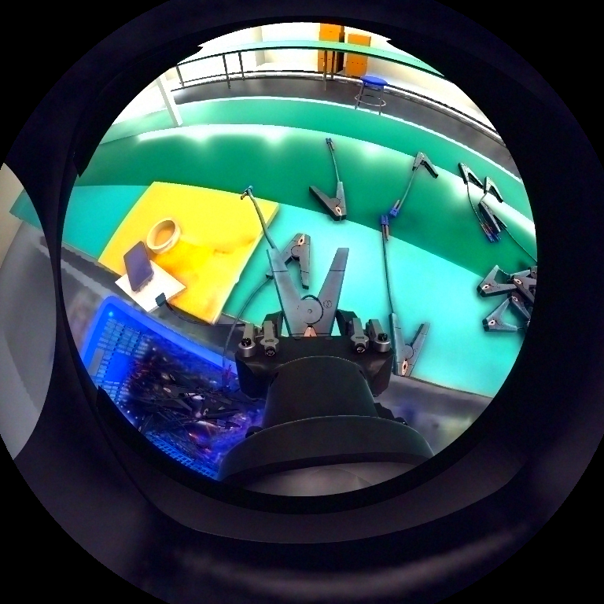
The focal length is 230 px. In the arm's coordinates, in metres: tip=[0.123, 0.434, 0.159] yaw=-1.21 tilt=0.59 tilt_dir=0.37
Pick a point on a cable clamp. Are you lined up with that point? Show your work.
Cable clamp: at (299, 247)
Going straight down, the gripper lands at: (307, 339)
Gap right in the image ≈ -0.011 m
Gap up in the image ≈ 0.185 m
Image right, in the arm's axes = (cos(yaw), sin(yaw)) = (cos(-1.21), sin(-1.21)) = (0.353, -0.936)
Image up, in the arm's axes = (-sin(yaw), cos(yaw)) = (0.936, 0.353)
Move = gap right * image right + gap up * image up = -0.011 * (0.353, -0.936) + 0.185 * (0.936, 0.353) = (0.169, 0.076) m
New position = tip + move = (0.123, 0.434) + (0.169, 0.076) = (0.292, 0.510) m
Distance to move = sqrt(0.169^2 + 0.076^2) = 0.185 m
Lined up (within 0.02 m)? 0.185 >= 0.02, so no
